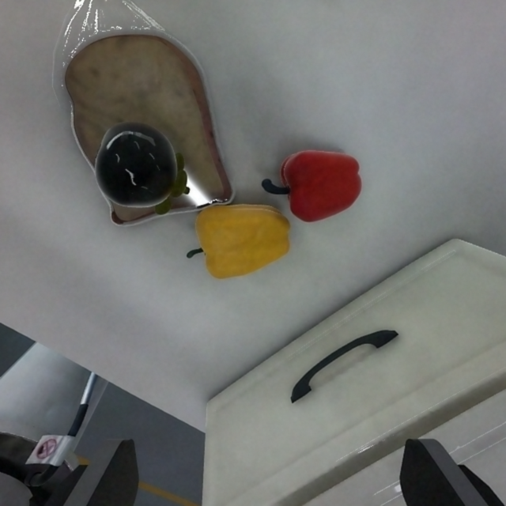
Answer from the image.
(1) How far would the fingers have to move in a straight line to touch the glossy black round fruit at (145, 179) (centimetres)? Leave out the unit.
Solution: 16.8
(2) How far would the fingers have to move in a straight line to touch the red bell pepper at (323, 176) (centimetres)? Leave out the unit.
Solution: 18.5
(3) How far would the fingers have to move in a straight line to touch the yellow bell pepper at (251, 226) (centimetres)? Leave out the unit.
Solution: 16.0
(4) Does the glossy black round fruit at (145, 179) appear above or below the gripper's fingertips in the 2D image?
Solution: above
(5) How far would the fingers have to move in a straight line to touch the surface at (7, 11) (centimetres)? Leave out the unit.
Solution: 32.7
